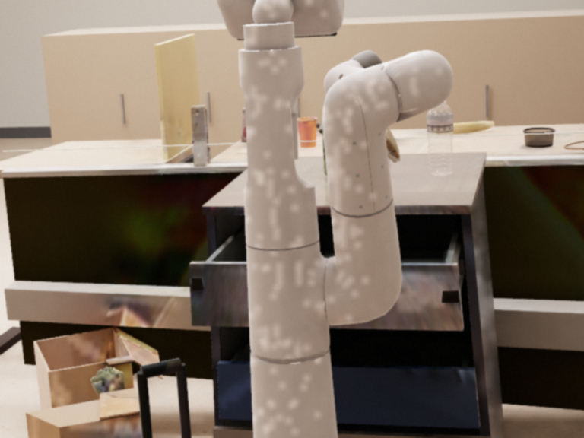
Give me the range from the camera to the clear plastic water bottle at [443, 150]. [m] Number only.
2.64
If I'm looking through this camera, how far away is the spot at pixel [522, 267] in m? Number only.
3.09
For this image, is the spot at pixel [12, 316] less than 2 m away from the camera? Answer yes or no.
no
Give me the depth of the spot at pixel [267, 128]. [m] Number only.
2.02
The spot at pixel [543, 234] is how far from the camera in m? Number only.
3.06
